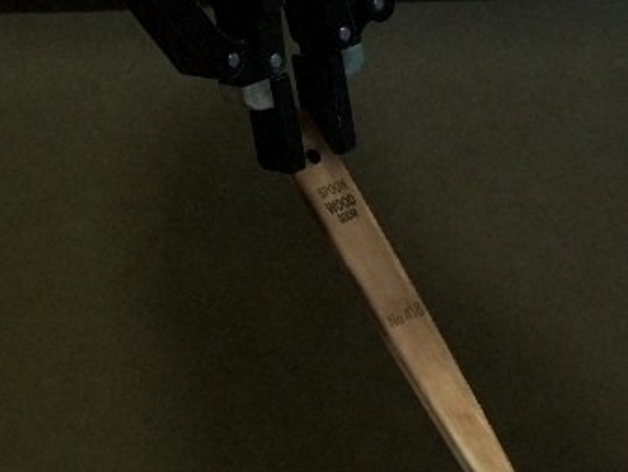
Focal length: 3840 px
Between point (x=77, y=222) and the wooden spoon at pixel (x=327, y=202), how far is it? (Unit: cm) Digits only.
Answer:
41
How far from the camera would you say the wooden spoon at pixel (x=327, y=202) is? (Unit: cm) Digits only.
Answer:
143
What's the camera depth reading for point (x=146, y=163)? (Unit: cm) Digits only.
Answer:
182
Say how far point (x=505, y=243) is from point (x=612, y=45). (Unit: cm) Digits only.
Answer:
11
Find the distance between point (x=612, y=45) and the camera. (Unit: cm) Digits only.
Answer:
184
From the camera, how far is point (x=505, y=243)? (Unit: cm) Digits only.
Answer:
185
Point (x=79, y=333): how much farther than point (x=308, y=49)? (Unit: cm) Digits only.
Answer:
40
